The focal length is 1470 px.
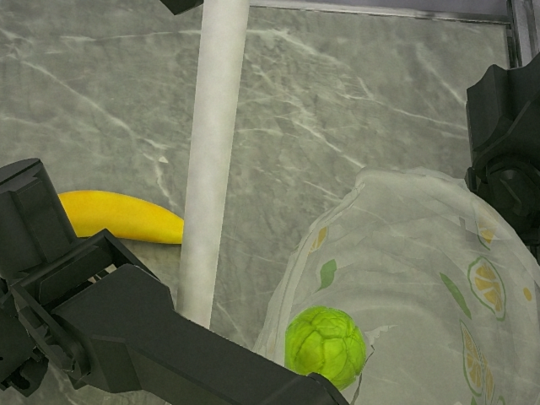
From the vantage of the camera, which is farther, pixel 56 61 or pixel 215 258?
pixel 56 61

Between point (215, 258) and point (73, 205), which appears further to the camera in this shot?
point (73, 205)

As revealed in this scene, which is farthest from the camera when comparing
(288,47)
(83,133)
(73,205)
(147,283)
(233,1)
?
(288,47)

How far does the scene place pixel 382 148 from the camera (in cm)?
131.6

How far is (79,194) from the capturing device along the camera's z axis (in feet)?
3.95

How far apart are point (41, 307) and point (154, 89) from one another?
1.462ft

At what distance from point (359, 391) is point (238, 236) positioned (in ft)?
0.57

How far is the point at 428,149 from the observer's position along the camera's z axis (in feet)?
4.33

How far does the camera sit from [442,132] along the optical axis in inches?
52.55

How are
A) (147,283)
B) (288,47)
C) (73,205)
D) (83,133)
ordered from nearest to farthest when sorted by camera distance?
(147,283), (73,205), (83,133), (288,47)

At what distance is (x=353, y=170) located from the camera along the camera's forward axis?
1297mm

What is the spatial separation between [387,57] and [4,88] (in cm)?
35.6

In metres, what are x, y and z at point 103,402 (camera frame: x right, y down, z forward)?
(-0.128, 0.154, 1.130)

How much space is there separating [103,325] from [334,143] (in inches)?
18.40

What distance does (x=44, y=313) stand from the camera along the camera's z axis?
3.015ft

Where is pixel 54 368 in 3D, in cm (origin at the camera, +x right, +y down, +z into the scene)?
(-16.8, 12.9, 114.5)

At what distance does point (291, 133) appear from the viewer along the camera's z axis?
131.6 centimetres

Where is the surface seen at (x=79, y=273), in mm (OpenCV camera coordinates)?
(-122, 46, 947)

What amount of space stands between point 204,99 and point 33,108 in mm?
489

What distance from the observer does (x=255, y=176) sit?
128.2cm

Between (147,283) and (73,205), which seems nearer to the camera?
(147,283)

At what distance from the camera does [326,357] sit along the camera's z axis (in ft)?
3.62

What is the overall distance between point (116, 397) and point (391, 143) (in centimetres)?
35.8
